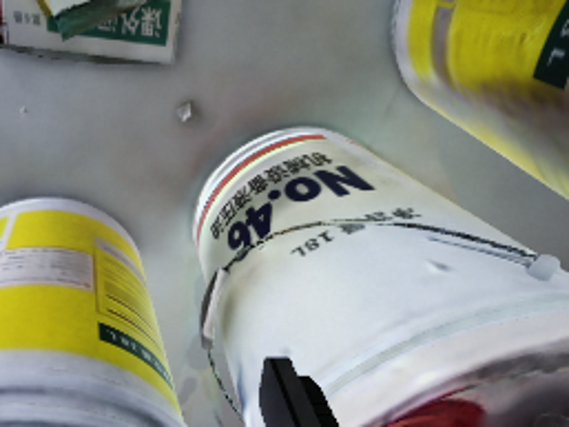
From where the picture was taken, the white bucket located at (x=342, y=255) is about 14.7 inches away.
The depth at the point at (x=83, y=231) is 18.5 inches.
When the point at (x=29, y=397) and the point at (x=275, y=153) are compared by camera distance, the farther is the point at (x=275, y=153).
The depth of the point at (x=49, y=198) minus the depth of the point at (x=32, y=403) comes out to 10.5 inches.
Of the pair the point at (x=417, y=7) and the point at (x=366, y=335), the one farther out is the point at (x=417, y=7).
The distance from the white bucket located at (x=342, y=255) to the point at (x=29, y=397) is 9.7 inches.
